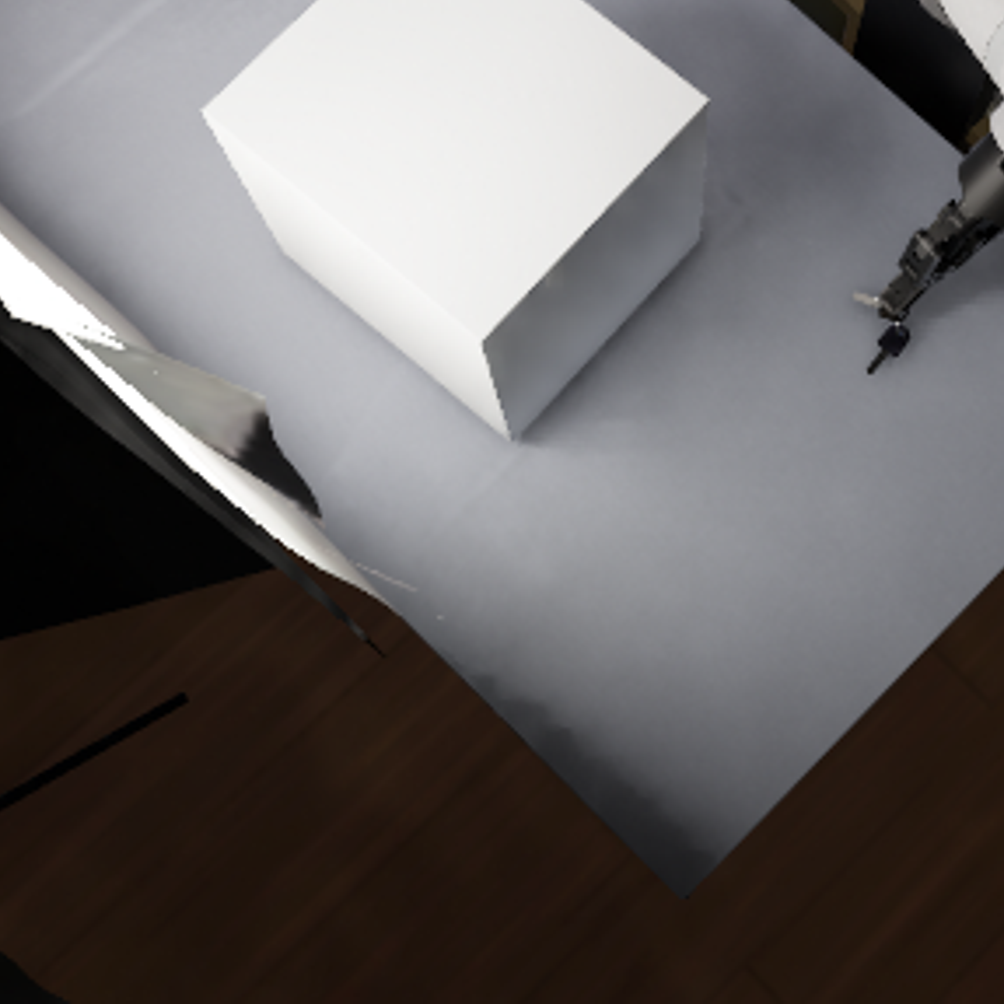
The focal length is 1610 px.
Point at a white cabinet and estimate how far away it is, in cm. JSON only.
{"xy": [425, 131], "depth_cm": 107.5}
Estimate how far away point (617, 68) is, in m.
1.095
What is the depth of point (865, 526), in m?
1.277
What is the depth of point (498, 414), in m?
1.212
